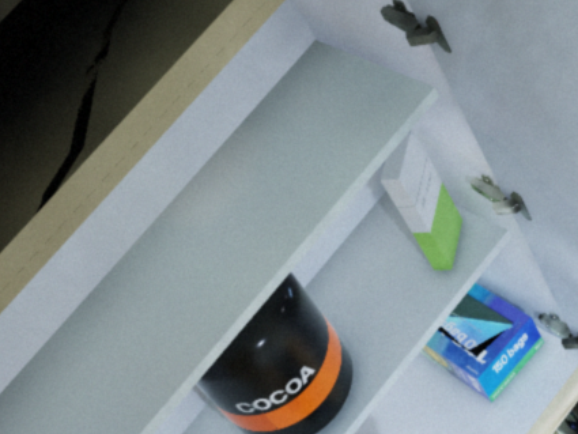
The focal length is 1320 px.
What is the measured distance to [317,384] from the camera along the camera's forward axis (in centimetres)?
178.2

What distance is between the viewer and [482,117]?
1.641 metres

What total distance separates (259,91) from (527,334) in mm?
630

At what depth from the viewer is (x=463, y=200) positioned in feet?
6.370

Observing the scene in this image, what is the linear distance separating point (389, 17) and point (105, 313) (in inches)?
20.40

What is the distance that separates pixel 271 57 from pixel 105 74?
18.46 inches

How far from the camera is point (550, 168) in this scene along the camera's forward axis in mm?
1609

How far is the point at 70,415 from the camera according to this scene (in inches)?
63.47

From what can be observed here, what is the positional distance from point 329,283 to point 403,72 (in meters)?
0.407

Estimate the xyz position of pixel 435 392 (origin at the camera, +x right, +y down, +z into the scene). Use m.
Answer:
(0.242, 0.289, 2.178)

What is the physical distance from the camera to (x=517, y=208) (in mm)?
1781

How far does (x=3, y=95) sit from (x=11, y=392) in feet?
1.458

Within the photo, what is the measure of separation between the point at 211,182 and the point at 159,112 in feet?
1.402

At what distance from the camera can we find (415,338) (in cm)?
186.9

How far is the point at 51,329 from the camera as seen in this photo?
66.99 inches

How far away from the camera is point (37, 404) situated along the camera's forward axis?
5.398 ft

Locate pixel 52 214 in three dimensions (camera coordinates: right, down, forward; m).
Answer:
(-0.229, -0.003, 1.283)

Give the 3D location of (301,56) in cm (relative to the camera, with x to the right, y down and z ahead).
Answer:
(1.7, -22.1, 182.5)
